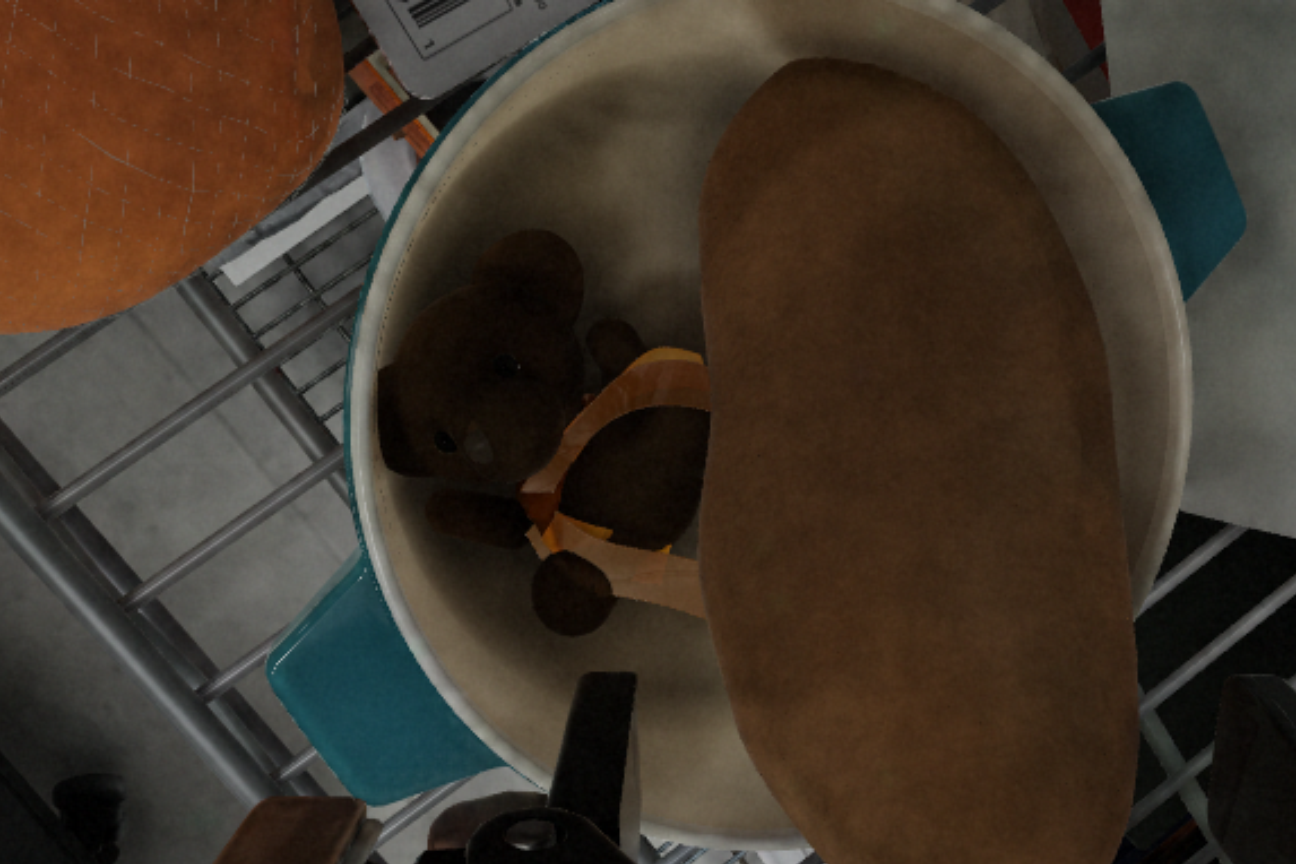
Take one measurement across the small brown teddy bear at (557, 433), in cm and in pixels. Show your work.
True size ≈ 5.6 cm
Edge pixels: (418, 314), (678, 538)
Size in the image = sqrt((678 - 418)^2 + (538 - 314)^2) = 343 px
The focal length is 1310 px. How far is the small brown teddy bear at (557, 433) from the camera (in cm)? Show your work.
Distance from the camera = focal length * true size / size in the image = 1310 * 5.6 / 343 = 21.4 cm
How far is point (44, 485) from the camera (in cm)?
23.3
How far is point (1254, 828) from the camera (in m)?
0.155
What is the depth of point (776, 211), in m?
0.197
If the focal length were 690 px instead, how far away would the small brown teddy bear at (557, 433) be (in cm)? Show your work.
Distance from the camera = focal length * true size / size in the image = 690 * 5.6 / 343 = 11.3 cm
